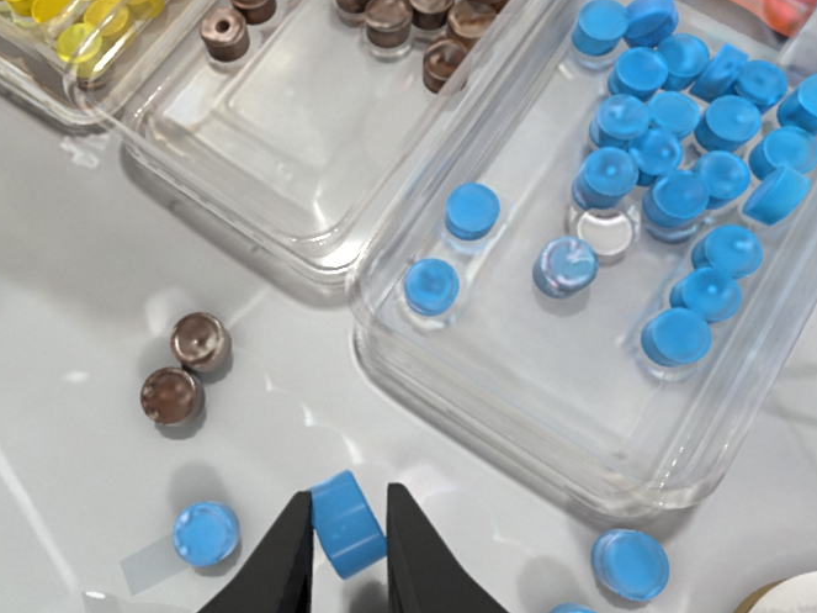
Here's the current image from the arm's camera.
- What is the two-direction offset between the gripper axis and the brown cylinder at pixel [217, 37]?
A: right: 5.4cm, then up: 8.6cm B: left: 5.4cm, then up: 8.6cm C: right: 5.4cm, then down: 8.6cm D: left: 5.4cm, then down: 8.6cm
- B: left: 5.4cm, then up: 8.6cm
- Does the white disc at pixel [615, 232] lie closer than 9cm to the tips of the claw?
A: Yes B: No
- B: No
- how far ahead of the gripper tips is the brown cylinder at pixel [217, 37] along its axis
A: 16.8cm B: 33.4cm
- A: 16.8cm
